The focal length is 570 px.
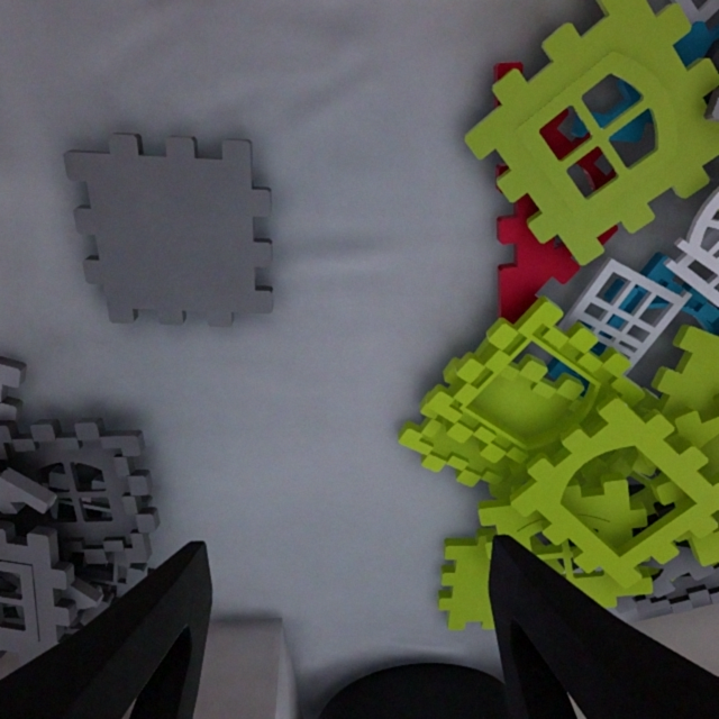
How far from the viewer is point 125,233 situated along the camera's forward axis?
15.6 centimetres

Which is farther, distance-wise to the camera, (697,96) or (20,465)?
(20,465)

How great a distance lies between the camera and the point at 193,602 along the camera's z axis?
0.097m

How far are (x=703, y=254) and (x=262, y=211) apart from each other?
117 millimetres

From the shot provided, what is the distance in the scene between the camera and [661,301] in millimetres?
173

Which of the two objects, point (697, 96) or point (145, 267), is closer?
point (697, 96)

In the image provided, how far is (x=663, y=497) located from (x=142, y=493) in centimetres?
16.7

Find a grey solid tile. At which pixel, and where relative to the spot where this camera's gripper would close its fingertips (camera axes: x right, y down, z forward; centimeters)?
[196,216], offset (-4.3, -7.8, 4.6)

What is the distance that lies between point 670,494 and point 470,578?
8.3cm

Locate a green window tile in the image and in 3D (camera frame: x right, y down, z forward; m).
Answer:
[617,48], at (0.060, -0.072, 0.132)

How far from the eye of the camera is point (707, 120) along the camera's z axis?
13.6 centimetres

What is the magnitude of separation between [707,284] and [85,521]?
0.206 metres

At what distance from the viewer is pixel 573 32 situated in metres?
0.131

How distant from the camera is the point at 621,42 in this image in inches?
5.16

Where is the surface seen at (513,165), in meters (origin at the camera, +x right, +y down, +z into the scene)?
(0.040, -0.050, 0.147)

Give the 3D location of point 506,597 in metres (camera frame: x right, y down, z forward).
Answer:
(0.025, 0.041, 0.098)

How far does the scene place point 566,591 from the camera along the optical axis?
8.1cm

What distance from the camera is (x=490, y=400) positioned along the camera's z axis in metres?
0.185

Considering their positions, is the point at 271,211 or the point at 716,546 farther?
the point at 716,546
